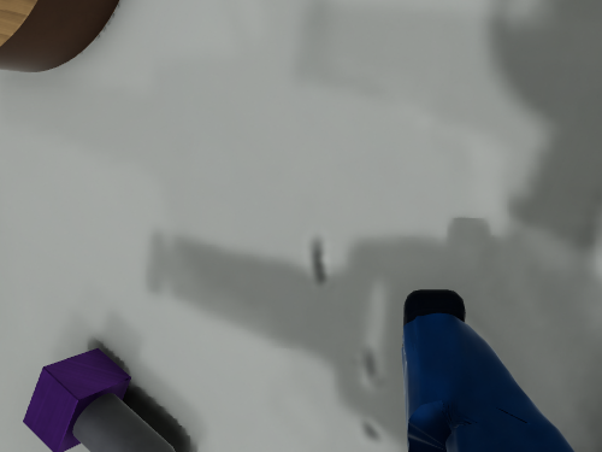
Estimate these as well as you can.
Measured at the fingertips, my distance to the bushing is 10.8cm.
The gap between the jaw tips and point (x=407, y=282) is about 4.7cm.
Measured in the wrist cam image, point (x=322, y=428)'s vertical distance from the end effector's aim line is 6.2cm down.
In the wrist camera view, aligning the jaws with point (x=281, y=335) takes a move of 1.7cm left and 4.4cm down.
The approach-axis offset between the TCP and point (x=281, y=335) is 4.5cm.
